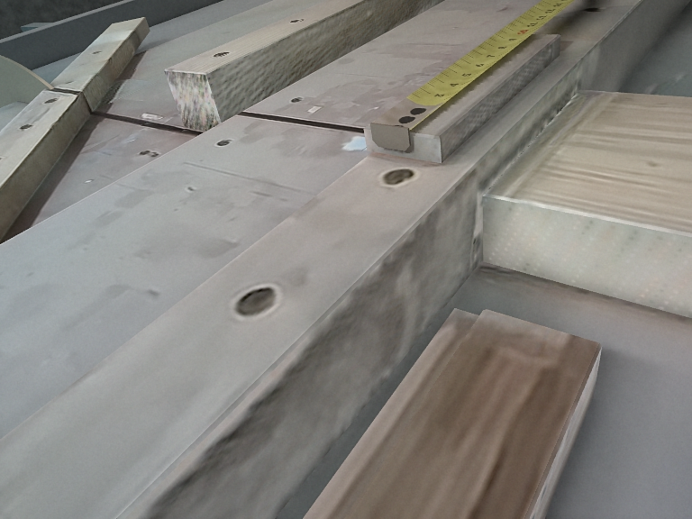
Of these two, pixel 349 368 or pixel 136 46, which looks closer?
pixel 349 368

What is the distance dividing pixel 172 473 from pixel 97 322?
84 millimetres

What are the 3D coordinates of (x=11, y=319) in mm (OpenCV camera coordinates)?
(-106, 19, 168)

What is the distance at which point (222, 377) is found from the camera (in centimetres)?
10.5

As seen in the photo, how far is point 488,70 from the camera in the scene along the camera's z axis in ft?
0.64

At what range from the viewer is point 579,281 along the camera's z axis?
0.530ft

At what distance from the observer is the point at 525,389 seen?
0.11 m

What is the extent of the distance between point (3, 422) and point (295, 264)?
83 mm

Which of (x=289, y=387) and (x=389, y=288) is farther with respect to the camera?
(x=389, y=288)

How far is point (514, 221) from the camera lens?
0.16 meters

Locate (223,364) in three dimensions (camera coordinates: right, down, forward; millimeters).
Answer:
(-25, 21, 108)

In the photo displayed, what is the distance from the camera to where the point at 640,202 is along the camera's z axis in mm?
148

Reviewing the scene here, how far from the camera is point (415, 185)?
0.505 feet

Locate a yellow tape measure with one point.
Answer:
(464, 71)

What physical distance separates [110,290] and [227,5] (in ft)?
2.38

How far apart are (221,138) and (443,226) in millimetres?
153

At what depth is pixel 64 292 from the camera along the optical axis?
0.577ft

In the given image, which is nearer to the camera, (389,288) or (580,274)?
(389,288)
